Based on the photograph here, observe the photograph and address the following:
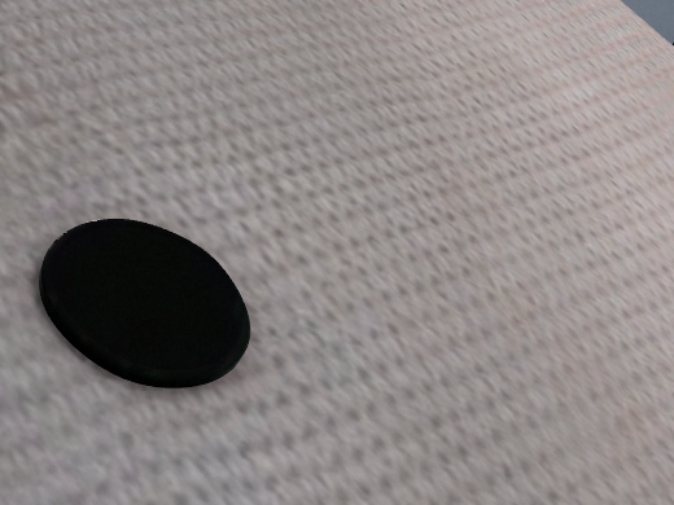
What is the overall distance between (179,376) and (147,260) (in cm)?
4.5

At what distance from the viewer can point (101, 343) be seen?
41.3cm

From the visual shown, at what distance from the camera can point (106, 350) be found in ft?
1.350

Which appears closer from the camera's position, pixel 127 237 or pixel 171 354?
pixel 171 354

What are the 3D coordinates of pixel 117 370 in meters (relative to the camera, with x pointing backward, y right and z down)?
(-0.410, -0.057, 0.031)

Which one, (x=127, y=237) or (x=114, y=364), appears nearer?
(x=114, y=364)

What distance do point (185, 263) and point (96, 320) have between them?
4.2 cm

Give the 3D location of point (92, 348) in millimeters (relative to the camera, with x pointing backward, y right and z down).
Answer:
(-410, -63, 25)

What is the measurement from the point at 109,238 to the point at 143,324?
0.034 metres

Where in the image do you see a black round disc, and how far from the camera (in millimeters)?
[163,286], 441 millimeters

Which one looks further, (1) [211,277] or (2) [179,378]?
(1) [211,277]

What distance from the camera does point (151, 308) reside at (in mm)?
431

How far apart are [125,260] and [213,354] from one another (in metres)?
0.039

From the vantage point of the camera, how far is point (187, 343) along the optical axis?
0.427 metres

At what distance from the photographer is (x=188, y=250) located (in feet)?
1.500

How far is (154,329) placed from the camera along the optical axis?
1.397 ft

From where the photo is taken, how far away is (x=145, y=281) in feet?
1.441

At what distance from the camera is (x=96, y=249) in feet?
1.447
